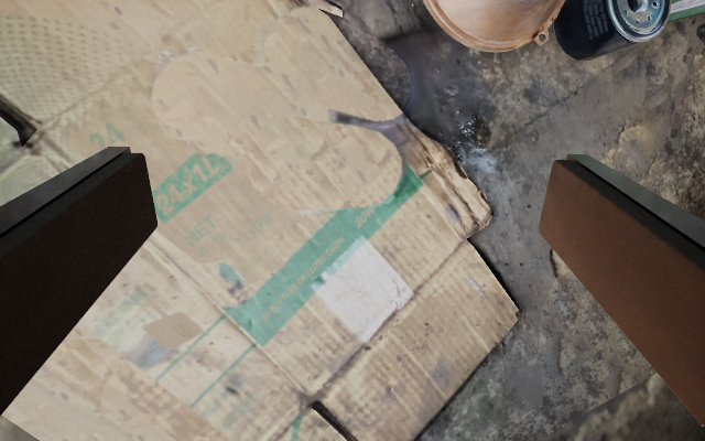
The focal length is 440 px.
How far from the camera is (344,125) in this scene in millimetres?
354

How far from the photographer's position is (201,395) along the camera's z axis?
12.93 inches

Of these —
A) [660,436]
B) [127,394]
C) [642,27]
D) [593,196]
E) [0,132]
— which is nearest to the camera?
[593,196]

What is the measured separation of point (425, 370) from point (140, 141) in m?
0.291

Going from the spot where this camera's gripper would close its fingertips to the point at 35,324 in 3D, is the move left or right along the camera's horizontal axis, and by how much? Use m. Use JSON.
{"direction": "left", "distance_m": 0.037}

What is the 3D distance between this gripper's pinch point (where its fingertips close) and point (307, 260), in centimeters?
27.0

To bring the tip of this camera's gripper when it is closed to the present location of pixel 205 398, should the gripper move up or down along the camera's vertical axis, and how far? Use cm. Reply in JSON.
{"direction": "down", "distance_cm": 13.7}

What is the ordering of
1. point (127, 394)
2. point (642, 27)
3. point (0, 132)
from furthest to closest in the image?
point (642, 27) → point (127, 394) → point (0, 132)

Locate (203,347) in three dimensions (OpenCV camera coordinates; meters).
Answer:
(-0.110, 0.094, 0.327)

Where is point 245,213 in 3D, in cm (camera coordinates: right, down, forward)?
(-8.0, -0.5, 33.2)

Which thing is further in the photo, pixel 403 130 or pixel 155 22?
pixel 403 130

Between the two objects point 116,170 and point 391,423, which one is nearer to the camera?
point 116,170

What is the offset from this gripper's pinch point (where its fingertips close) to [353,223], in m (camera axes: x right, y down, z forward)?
(0.001, 0.007, 0.275)

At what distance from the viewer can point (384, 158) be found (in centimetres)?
36.6

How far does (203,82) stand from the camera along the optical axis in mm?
319

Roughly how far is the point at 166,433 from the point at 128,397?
0.128 feet

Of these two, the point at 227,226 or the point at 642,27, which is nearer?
the point at 227,226

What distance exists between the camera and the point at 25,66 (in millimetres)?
285

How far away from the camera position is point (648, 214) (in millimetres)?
60

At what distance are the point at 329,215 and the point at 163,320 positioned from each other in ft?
0.471

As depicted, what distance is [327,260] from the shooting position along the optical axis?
1.162 ft

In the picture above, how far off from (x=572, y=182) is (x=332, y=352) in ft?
1.017

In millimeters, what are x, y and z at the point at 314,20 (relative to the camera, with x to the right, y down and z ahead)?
(-29, -154, 342)

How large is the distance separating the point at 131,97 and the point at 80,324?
15.8 centimetres

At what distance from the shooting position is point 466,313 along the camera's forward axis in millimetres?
396

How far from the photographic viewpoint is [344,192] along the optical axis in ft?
1.168

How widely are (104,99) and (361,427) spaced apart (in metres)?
0.316
